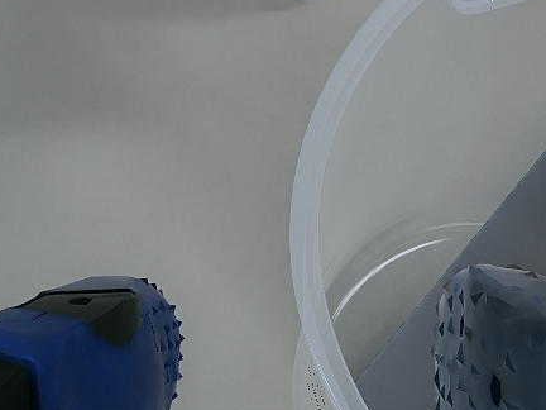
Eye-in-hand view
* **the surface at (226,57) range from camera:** 22.7 centimetres.
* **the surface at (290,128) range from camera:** 22.3 centimetres.
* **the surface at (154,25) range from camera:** 22.8 centimetres.
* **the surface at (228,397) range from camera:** 20.3 centimetres.
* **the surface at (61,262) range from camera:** 20.9 centimetres.
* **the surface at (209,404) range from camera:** 20.2 centimetres.
